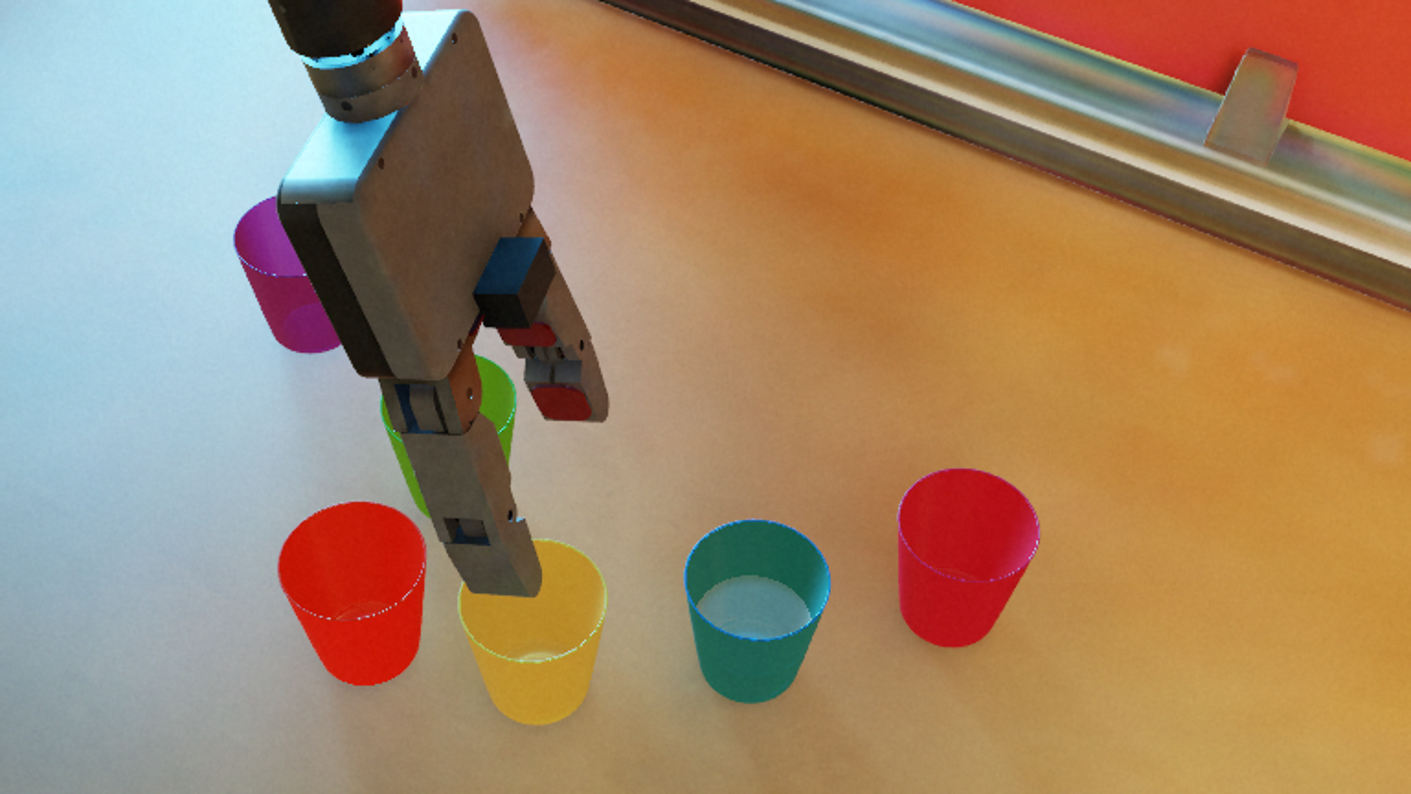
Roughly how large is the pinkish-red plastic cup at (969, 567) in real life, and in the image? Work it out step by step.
Actual span ≈ 10.0 cm
Opposite edges: (969, 469), (969, 645)
Span in pixels = 645 − 469 = 176 px
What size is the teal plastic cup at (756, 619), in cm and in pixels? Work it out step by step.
Actual span ≈ 10.2 cm
Opposite edges: (756, 520), (756, 703)
Span in pixels = 703 − 520 = 183 px
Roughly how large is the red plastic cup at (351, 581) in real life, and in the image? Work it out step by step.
Actual span ≈ 9.9 cm
Opposite edges: (351, 502), (351, 683)
Span in pixels = 683 − 502 = 181 px
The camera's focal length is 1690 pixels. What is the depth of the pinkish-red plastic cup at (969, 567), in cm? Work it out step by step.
Distance = focal length × actual span / span in pixels = 1690 × 10.0 / 176 = 96.0 cm
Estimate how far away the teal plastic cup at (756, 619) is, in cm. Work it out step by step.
Distance = focal length × actual span / span in pixels = 1690 × 10.2 / 183 = 94.2 cm
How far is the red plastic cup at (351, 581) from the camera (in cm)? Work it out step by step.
Distance = focal length × actual span / span in pixels = 1690 × 9.9 / 181 = 92.4 cm
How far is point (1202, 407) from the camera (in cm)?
110.1
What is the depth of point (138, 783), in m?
0.90
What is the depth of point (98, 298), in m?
1.13
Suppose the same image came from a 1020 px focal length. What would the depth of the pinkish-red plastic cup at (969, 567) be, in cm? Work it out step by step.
Distance = focal length × actual span / span in pixels = 1020 × 10.0 / 176 = 58.0 cm
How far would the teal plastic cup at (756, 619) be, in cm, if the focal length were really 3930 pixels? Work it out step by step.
Distance = focal length × actual span / span in pixels = 3930 × 10.2 / 183 = 219.0 cm
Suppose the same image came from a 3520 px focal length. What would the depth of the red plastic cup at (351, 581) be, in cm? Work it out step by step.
Distance = focal length × actual span / span in pixels = 3520 × 9.9 / 181 = 192.5 cm
